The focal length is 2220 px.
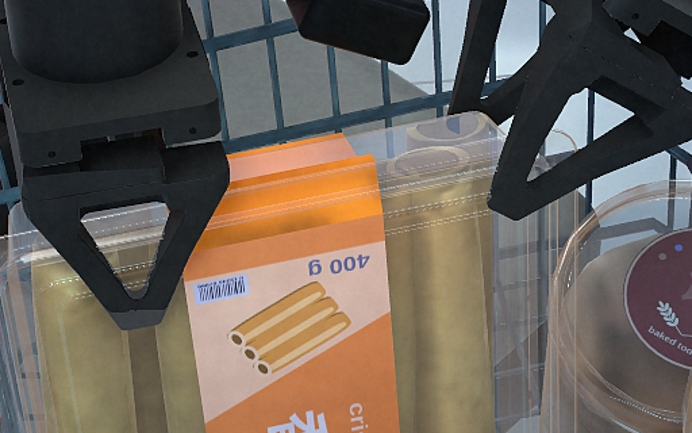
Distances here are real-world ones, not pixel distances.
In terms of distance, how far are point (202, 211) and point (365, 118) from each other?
27.7cm

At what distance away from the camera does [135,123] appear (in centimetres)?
70.0

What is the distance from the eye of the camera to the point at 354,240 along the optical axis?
773 millimetres

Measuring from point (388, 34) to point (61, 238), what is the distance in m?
0.127

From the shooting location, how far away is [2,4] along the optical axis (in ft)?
2.491

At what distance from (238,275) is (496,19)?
0.134 meters

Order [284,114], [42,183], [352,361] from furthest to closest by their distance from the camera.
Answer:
[284,114] > [352,361] > [42,183]

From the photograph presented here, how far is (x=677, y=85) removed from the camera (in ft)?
2.446

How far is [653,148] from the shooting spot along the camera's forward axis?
765 mm

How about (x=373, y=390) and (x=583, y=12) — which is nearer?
(x=583, y=12)

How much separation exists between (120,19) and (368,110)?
1.015 feet

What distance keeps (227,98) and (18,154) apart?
86.8 cm

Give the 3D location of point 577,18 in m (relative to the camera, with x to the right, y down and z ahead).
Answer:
(0.076, -0.065, 0.731)

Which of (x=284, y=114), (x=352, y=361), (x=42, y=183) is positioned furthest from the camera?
(x=284, y=114)

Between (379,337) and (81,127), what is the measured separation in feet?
0.519

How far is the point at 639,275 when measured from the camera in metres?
0.905

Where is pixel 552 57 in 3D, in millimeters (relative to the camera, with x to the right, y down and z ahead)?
(68, -53, 736)

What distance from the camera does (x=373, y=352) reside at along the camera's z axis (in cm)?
80.5

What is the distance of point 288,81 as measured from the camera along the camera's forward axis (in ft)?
5.250

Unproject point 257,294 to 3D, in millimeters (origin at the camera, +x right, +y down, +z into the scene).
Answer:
(-31, 27, 776)

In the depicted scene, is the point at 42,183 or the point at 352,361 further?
the point at 352,361

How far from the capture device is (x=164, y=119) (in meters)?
0.702

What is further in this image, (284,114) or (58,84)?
(284,114)
